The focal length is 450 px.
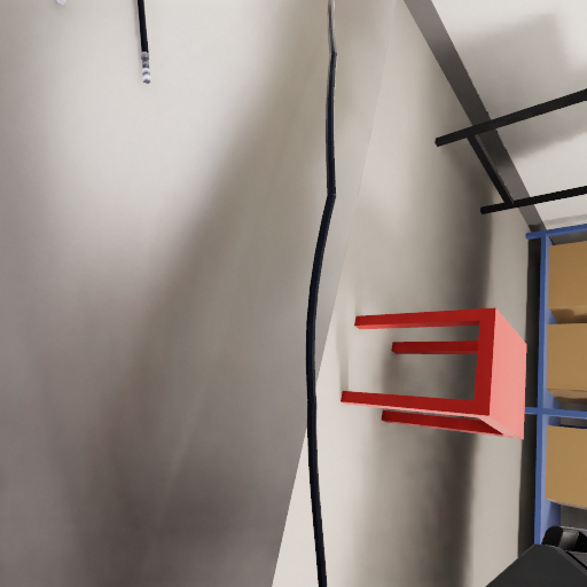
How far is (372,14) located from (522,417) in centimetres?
134.6

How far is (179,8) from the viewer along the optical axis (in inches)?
5.04

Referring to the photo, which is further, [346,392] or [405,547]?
[405,547]

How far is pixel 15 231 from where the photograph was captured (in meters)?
0.09

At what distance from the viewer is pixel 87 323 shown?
101 millimetres

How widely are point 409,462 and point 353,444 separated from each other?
392 millimetres

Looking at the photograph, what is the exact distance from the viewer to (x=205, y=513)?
12.1 cm

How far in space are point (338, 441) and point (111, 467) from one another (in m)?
1.35

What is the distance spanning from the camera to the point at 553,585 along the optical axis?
0.12 metres

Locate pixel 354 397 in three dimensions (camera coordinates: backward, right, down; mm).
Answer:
(-1369, 188, 318)

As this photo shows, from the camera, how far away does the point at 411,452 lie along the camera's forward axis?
1705 mm

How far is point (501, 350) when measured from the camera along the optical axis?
3.966ft

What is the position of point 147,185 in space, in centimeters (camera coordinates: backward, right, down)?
(-11.6, -3.8, -2.8)

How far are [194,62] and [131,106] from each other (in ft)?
0.09

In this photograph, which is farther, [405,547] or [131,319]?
[405,547]

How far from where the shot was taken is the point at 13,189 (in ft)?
0.30

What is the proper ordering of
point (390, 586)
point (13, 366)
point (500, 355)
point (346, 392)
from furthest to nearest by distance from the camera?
point (390, 586), point (346, 392), point (500, 355), point (13, 366)
